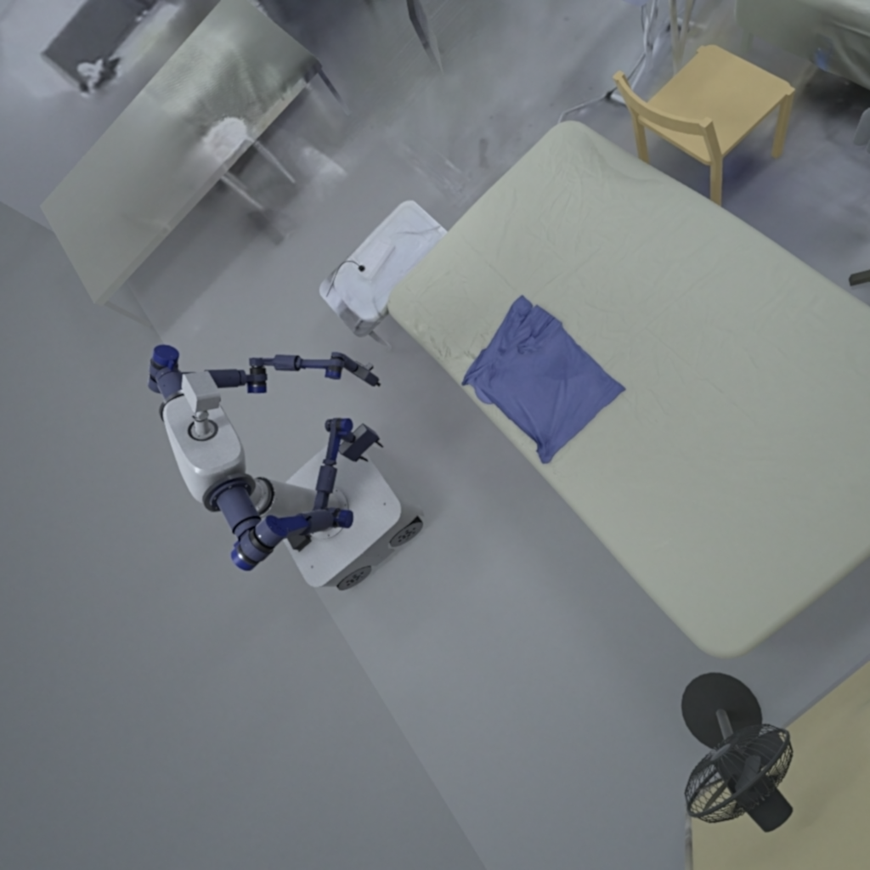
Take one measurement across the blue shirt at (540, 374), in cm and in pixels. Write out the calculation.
Actual size ≈ 40.4 cm
Edges: (503, 413), (574, 340)
Size in pixels = √((574 − 503)² + (413 − 340)²) = 102 px
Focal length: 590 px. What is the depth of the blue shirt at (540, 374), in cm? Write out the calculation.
Distance from the camera = focal length × actual size / size in pixels = 590 × 40.4 / 102 = 233.7 cm
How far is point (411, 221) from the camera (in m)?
2.988
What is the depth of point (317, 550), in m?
2.744
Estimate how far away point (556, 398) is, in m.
2.312
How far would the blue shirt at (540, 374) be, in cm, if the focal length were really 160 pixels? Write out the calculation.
Distance from the camera = focal length × actual size / size in pixels = 160 × 40.4 / 102 = 63.4 cm
